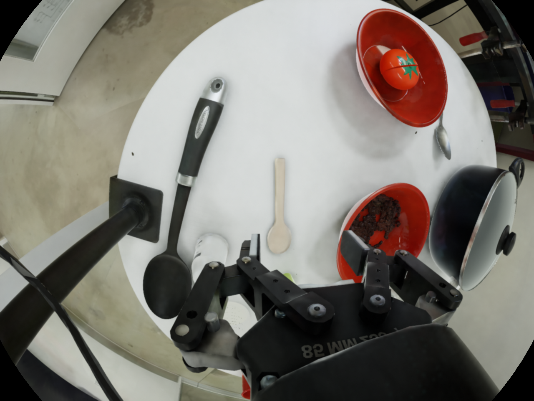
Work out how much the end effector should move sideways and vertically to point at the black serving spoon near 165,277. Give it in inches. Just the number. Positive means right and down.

(-7.1, +4.4)

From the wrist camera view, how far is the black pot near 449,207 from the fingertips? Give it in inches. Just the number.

11.7

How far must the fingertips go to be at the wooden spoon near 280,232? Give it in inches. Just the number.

4.2

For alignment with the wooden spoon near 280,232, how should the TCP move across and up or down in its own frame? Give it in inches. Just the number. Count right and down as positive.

(-0.3, +1.5)

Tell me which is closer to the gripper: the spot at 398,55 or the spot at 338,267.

spot at 338,267

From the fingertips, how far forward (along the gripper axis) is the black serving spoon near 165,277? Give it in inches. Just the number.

3.3

